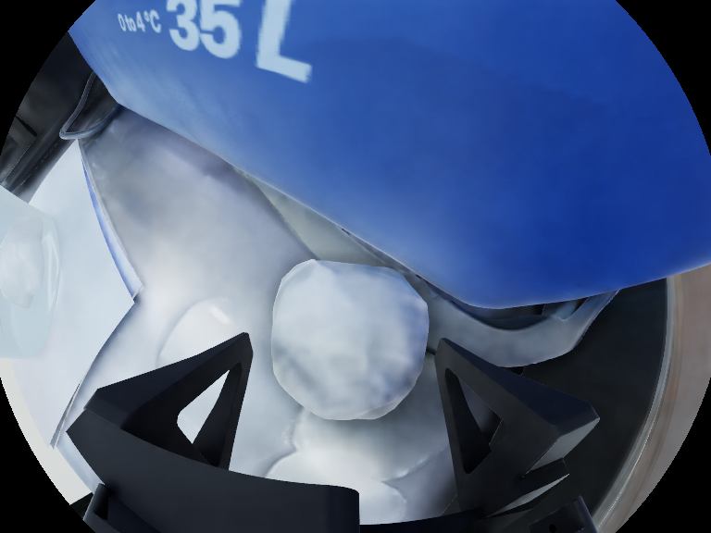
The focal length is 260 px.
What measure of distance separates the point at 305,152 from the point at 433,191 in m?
0.051

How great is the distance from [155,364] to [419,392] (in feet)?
0.589

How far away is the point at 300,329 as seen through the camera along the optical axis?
0.361 ft

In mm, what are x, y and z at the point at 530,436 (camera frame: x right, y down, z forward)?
(44, 43, 44)

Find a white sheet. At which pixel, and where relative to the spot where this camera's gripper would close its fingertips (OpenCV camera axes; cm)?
(85,318), offset (-20.8, 0.4, 0.5)

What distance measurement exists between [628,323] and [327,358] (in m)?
0.148

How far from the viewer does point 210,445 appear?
0.073 m

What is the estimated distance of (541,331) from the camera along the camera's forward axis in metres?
0.125

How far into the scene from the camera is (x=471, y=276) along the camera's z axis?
111mm

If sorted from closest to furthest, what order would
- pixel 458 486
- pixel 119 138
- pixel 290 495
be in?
1. pixel 290 495
2. pixel 458 486
3. pixel 119 138

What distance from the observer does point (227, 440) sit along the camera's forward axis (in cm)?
7.8

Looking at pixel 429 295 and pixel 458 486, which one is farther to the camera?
pixel 429 295

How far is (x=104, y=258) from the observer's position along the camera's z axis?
0.437 feet

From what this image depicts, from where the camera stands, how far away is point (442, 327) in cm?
15.7

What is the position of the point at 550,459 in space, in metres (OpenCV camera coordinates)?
(0.054, 0.054, 0.042)

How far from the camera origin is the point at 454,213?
77 millimetres

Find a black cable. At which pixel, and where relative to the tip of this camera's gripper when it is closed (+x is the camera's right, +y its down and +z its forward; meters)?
(109,115), offset (-0.289, -0.219, 0.052)

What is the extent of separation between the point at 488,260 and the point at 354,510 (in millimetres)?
91

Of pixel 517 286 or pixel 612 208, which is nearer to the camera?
pixel 612 208
